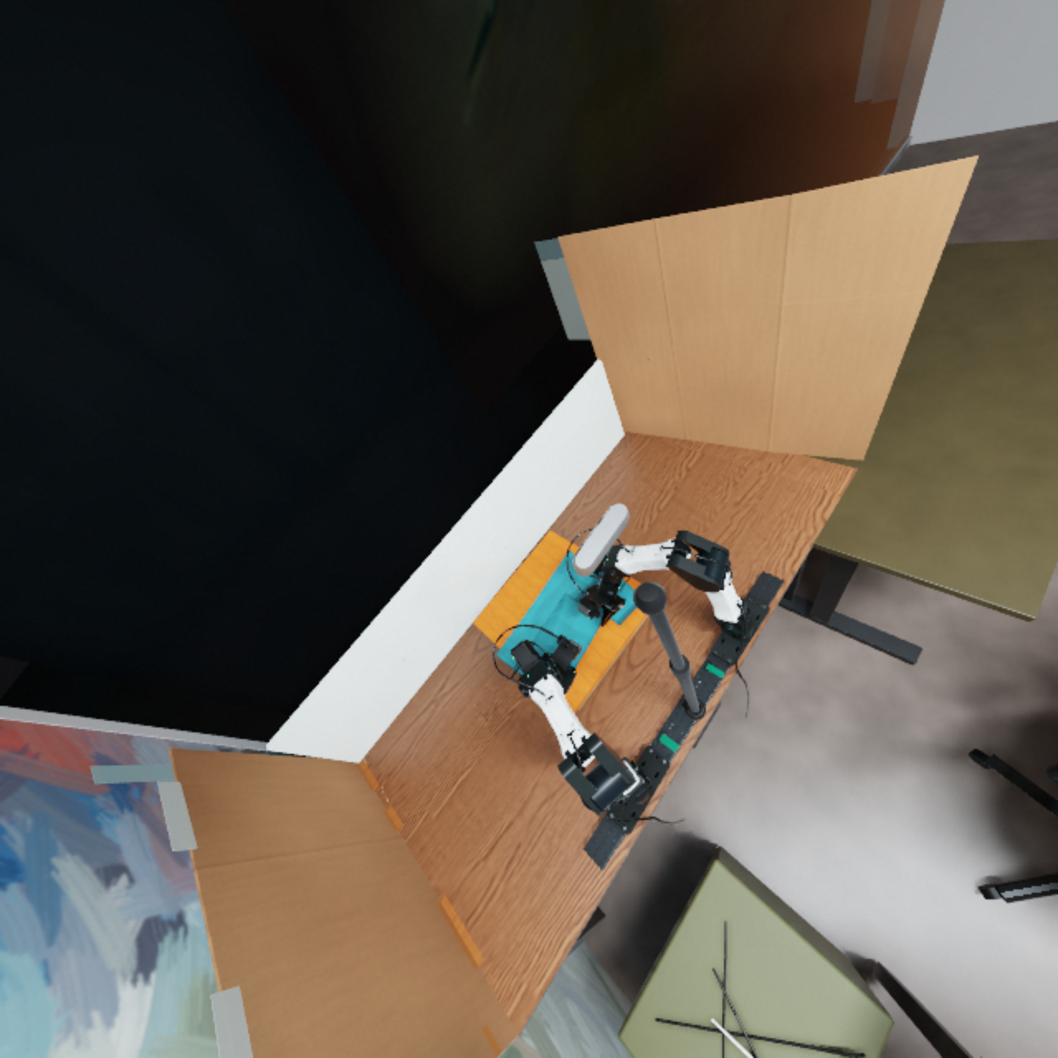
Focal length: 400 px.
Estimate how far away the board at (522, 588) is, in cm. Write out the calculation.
Physical size ≈ 43.3 cm
Opposite edges: (486, 635), (563, 539)
Size in pixels = √((563 − 486)² + (635 − 539)²) = 123 px
Depth = focal length × physical size / size in pixels = 400 × 43.3 / 123 = 140.8 cm
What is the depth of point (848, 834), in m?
1.38
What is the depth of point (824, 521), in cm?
123.5
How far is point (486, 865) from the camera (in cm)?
110.1
